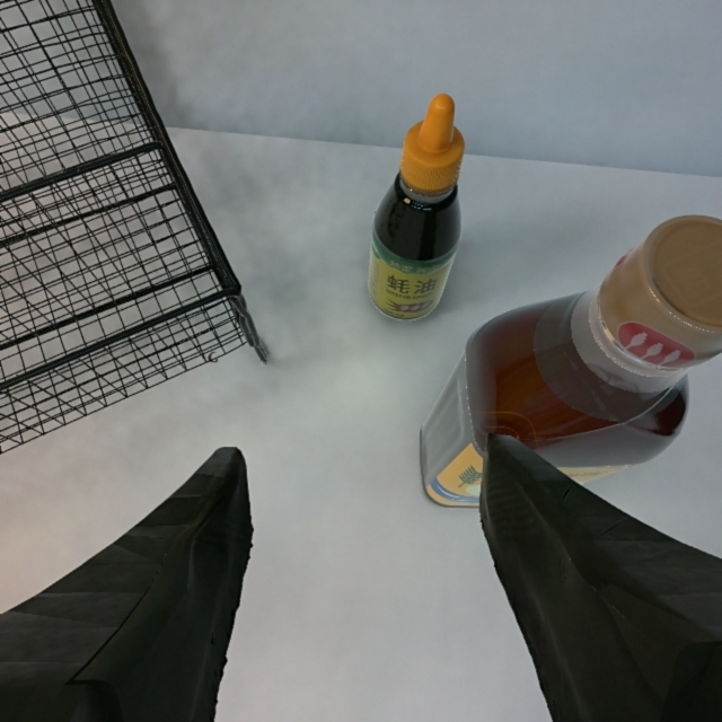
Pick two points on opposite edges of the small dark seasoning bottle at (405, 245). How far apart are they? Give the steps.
Physical span ≈ 5.2 cm
Opposite edges: (371, 239), (454, 255)
Apparent span = √((454 - 371)² + (255 - 239)²) = 85 px
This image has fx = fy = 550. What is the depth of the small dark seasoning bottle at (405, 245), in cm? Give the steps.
Distance = focal length × physical span / apparent span = 550 × 5.2 / 85 = 33.6 cm
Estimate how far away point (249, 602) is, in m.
0.338
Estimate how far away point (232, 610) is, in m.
0.102
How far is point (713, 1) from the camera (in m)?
0.331
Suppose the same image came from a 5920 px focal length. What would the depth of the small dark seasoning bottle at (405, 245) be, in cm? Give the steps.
Distance = focal length × physical span / apparent span = 5920 × 5.2 / 85 = 362.2 cm
